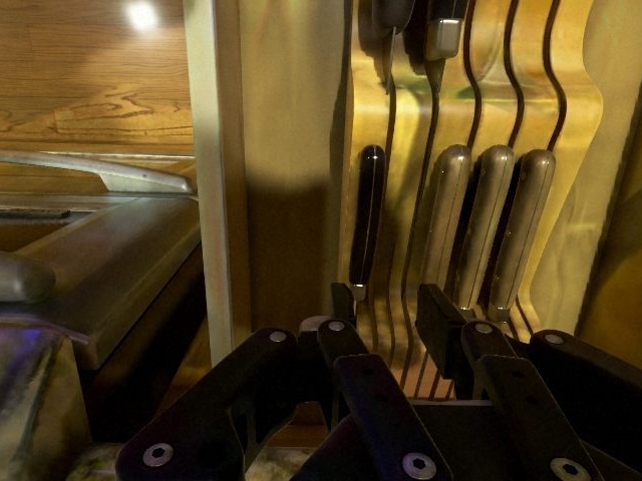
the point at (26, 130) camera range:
98.6 cm
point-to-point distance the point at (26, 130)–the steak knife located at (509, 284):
118.8 cm
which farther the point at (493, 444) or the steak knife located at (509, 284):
the steak knife located at (509, 284)
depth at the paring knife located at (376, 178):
21.2 cm
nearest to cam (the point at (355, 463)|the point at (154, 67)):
the point at (355, 463)
